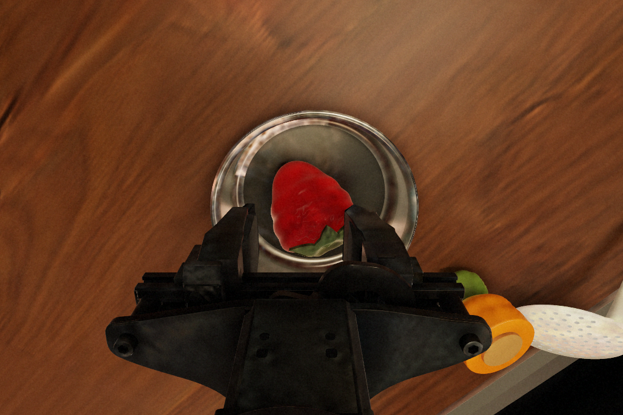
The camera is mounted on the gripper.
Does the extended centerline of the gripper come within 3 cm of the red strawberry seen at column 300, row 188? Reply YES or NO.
YES
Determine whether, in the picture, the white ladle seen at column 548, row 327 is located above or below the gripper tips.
below
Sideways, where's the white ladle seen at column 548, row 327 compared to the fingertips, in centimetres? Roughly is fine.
right: 13 cm
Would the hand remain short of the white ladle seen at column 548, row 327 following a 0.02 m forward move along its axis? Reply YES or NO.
YES
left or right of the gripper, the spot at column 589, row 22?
right
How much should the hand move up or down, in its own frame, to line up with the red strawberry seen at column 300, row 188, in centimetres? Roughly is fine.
up: 1 cm
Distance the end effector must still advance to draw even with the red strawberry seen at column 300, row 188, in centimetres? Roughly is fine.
2 cm
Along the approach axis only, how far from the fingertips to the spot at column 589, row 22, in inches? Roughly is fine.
2 in
